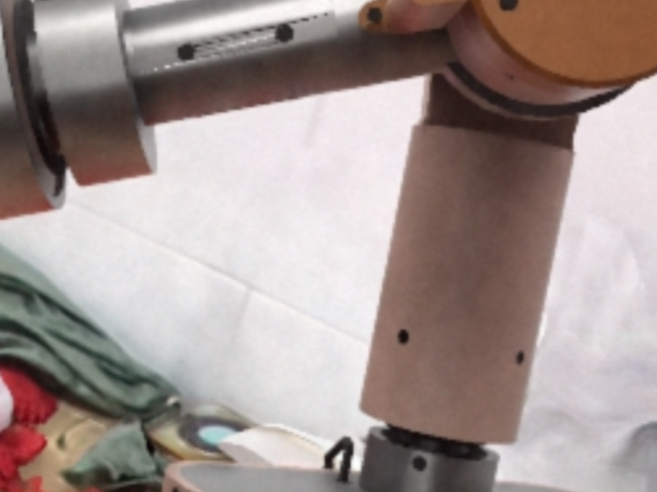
depth order the spot at pixel x=441, y=278 vs the spot at pixel x=600, y=430 - farther = spot at pixel x=600, y=430
depth order the spot at pixel x=331, y=85 vs the spot at pixel x=587, y=255 - farther = spot at pixel x=587, y=255
depth order the spot at pixel x=482, y=370 vs the spot at pixel x=79, y=456 - farther = spot at pixel x=79, y=456
camera range to the spot at pixel x=155, y=87 (inches) = 11.4
3D dist the spot at pixel x=155, y=87 to the spot at pixel x=441, y=278 (inches) = 3.5
